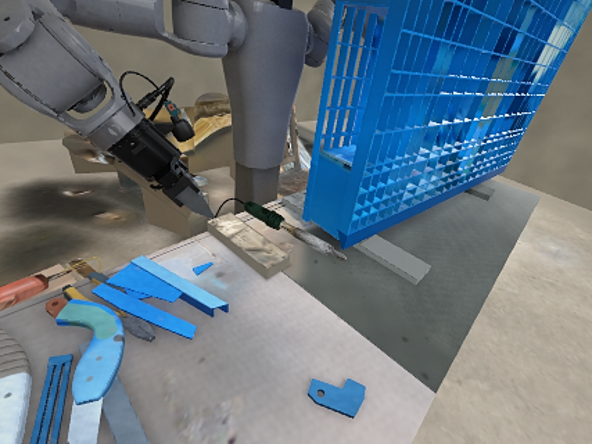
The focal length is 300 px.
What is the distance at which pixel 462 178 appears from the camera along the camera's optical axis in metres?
1.040

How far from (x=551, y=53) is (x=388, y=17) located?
0.947m

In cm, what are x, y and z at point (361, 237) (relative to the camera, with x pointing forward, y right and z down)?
(73.1, 16.5, 4.1)

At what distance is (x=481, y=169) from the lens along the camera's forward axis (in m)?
1.142

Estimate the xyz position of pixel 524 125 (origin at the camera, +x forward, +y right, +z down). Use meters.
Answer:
(1.214, 0.985, -0.413)

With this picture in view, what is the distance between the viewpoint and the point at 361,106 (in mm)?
713

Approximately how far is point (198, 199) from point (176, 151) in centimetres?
7.8

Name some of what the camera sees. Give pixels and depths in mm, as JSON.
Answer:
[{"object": "green handled soldering iron", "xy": [272, 222], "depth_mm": 756}, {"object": "wooden block", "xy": [230, 232], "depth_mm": 700}, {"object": "grey board", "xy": [406, 265], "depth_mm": 689}, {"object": "blue plastic pallet", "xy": [426, 150], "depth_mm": 748}, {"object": "blue handled hand saw", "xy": [93, 365], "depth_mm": 393}]

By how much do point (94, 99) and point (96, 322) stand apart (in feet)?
1.015

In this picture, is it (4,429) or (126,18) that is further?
(126,18)

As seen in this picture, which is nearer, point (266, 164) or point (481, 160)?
point (266, 164)

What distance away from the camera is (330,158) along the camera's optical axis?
0.669 metres

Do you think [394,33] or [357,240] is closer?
[394,33]

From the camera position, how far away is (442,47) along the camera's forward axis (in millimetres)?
576

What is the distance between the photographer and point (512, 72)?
2.789 feet

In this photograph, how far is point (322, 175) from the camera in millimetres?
700

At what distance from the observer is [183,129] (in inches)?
17.26

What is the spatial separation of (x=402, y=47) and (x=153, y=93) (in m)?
0.408
